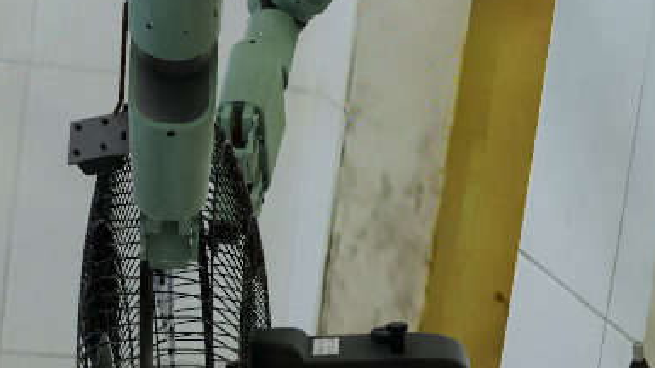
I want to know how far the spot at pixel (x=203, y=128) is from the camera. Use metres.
around 1.06 m
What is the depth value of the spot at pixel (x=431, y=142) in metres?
around 2.80 m
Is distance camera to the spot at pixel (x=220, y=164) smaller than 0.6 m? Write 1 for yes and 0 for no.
0
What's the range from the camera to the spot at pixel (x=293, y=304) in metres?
around 2.94 m
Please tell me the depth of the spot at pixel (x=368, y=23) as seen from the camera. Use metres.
around 2.74 m
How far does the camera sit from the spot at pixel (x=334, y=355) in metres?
around 1.41 m
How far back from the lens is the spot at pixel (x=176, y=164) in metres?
around 1.08 m
